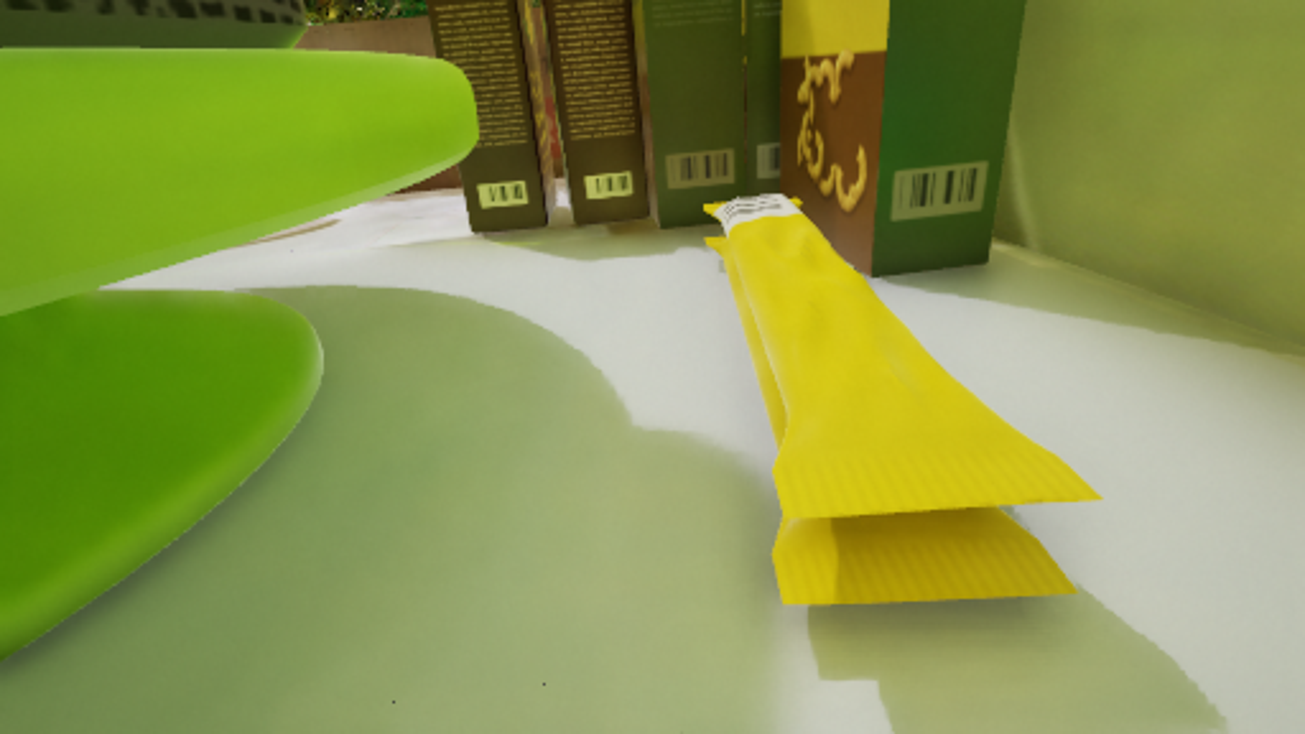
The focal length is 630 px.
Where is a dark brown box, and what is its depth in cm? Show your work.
Pixel: (605, 26)
Endpoints: (555, 114), (639, 104)
Size in the image = sqrt((639 - 555)^2 + (114 - 104)^2) = 85 px
Real size: about 3.7 cm
Distance from the camera = focal length * real size / size in the image = 630 * 3.7 / 85 = 27.4 cm
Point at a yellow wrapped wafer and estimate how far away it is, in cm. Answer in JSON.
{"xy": [824, 347], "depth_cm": 9.6}
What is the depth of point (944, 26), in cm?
16.7
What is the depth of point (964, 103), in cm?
17.6
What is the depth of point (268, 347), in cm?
15.3
